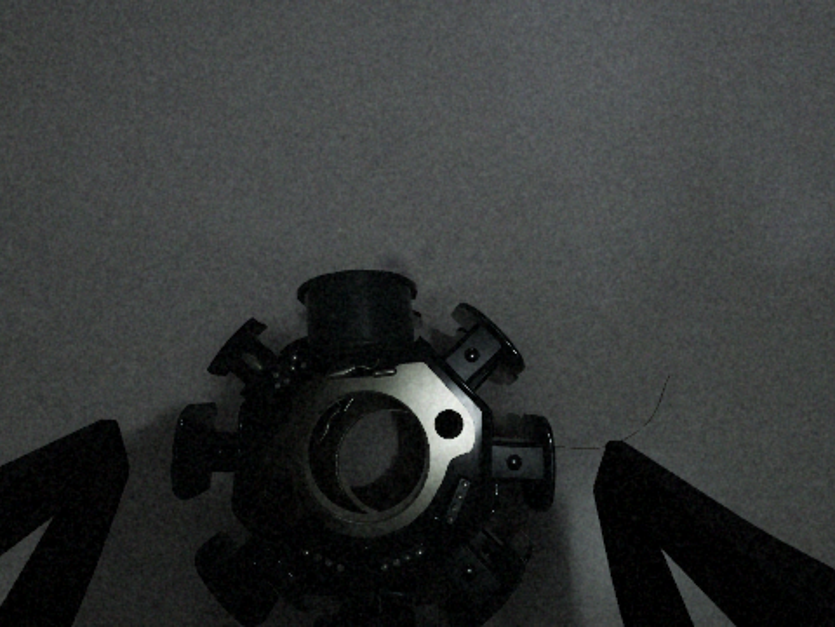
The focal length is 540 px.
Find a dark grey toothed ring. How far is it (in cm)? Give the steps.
Pixel: (343, 324)
Endpoints: (172, 448), (554, 448)
Span in pixels = 554 - 172 = 382 px
Real span: about 8.7 cm
Depth = focal length * real span / span in pixels = 540 * 8.7 / 382 = 12.3 cm
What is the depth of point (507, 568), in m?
0.12
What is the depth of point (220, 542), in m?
0.13
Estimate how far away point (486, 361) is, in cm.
12.7
